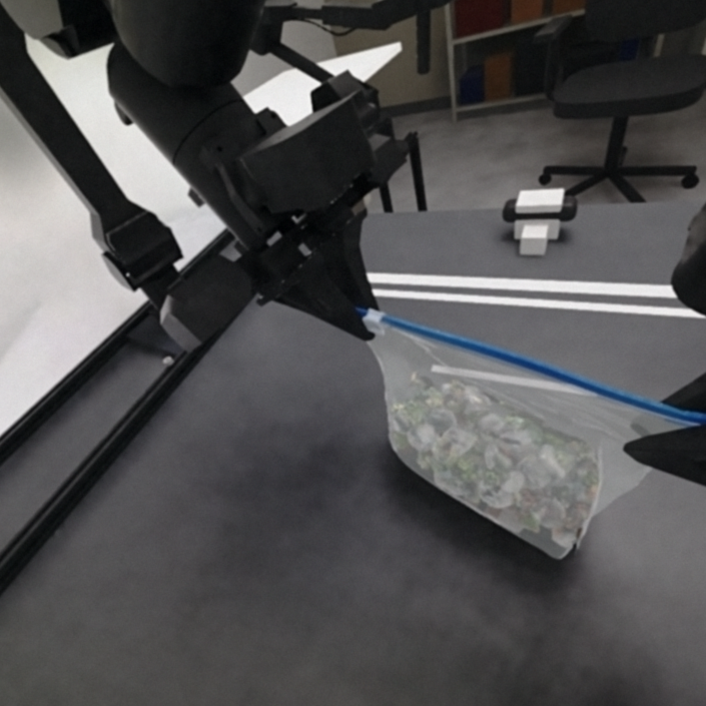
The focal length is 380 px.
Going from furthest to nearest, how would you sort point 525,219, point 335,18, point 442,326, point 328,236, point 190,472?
point 335,18 > point 525,219 > point 442,326 > point 190,472 > point 328,236

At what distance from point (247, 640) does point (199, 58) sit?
14.00 inches

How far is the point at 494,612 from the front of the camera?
0.844ft

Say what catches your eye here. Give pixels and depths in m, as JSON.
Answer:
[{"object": "clear resealable bag", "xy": [513, 413], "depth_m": 0.214}]

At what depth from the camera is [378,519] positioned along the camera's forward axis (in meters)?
0.316

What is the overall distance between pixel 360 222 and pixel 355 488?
22.6 cm

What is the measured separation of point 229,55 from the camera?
0.523ft

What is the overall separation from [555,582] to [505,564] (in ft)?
0.102

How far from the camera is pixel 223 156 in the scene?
18.9 cm

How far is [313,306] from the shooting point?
252 millimetres

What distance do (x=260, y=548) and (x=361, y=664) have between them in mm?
115

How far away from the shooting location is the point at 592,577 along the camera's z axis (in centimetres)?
25.7

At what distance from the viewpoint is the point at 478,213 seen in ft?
1.935

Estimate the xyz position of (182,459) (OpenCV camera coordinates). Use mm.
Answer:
(-183, 113, 410)

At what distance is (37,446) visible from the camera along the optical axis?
19.05 inches

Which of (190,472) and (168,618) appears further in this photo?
(190,472)

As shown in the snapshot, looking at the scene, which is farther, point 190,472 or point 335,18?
point 335,18

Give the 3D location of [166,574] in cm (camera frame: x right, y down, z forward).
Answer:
(-16.0, 18.9, 33.1)
